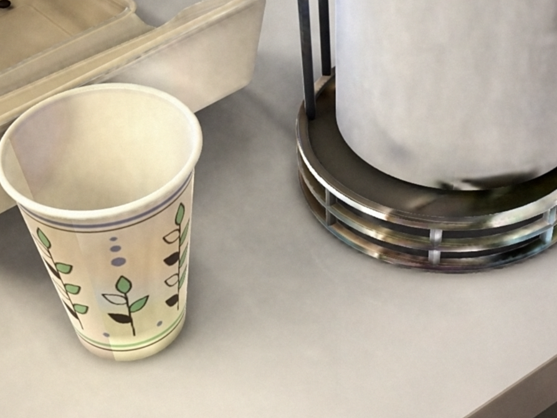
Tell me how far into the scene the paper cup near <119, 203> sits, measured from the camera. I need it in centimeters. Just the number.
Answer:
50.6
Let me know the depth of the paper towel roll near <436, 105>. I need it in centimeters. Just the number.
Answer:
48.5
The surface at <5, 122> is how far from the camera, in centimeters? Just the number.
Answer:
45.7
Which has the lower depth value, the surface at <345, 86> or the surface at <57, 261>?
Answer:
surface at <57, 261>
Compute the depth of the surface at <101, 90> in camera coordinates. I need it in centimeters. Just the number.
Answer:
46.9
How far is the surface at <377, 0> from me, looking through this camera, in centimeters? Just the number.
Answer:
46.6
